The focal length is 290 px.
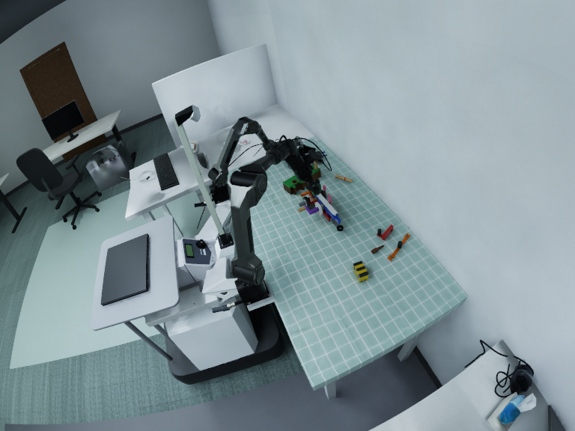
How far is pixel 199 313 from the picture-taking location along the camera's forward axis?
1.163 m

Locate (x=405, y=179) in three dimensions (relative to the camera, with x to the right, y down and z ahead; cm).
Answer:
(43.6, -13.4, 98.9)

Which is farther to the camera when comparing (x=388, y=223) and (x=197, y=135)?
(x=197, y=135)

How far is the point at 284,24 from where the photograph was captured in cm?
143.2

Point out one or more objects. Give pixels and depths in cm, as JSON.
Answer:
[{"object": "keyboard", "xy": [161, 164], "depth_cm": 178.0}, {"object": "laptop", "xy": [118, 275], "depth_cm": 102.8}]

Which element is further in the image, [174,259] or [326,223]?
[326,223]

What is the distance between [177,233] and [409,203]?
1.903m

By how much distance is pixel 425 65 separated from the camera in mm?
655

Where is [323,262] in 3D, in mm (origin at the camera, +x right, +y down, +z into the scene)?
(134, 172, 1037)

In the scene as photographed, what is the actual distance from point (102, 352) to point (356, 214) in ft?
6.453

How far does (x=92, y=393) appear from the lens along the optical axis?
137.4 centimetres

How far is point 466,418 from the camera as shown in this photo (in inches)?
21.35

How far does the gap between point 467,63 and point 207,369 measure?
165.7cm

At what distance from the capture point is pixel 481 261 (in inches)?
28.34

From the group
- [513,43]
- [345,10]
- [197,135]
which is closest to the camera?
[513,43]

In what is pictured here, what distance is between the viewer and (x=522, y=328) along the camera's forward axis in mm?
582

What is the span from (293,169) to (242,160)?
0.718 metres

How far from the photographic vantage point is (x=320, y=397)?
50.94 inches
